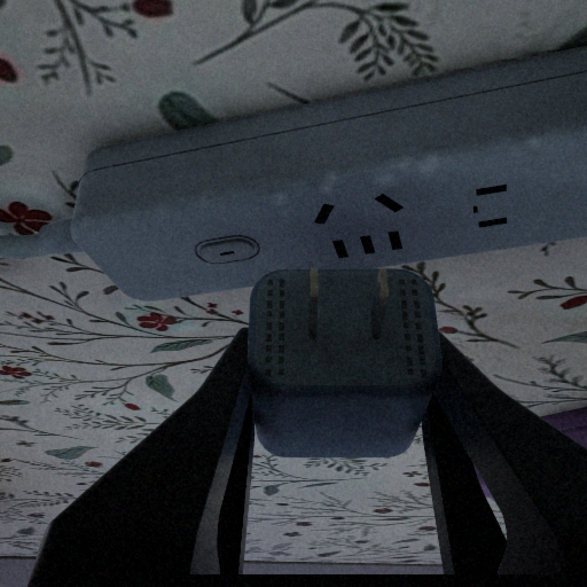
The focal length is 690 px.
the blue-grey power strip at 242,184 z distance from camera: 168 mm.
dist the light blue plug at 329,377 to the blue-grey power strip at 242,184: 59 mm.
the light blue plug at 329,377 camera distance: 133 mm.
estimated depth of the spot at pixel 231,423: 113 mm.
